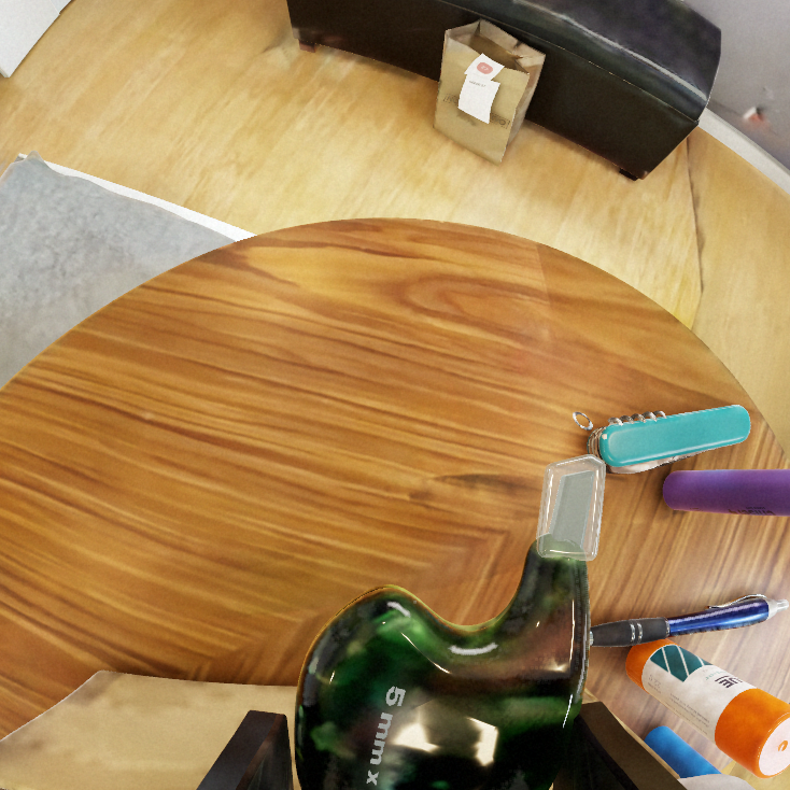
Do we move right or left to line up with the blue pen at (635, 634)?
right
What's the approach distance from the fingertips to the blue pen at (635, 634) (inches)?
4.7 inches
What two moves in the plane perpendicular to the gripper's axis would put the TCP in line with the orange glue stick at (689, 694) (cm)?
right 11.0 centimeters, down 3.9 centimeters
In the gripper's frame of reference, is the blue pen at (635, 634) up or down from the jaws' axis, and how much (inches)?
down 1.0 inches
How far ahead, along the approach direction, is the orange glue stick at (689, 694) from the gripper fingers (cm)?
7.7 centimeters
